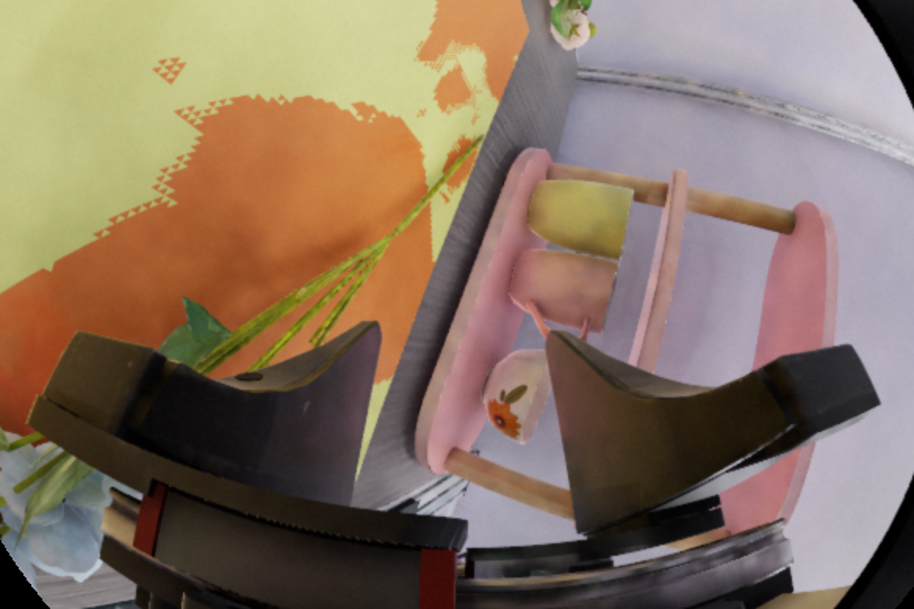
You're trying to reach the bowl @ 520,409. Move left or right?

right

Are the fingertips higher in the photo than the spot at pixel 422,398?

yes

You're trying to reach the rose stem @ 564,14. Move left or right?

right

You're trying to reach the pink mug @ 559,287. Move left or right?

right

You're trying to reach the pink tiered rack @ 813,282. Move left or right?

right

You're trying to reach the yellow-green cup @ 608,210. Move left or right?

right

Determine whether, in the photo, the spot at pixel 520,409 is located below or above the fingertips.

below

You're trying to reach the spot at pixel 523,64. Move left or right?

right

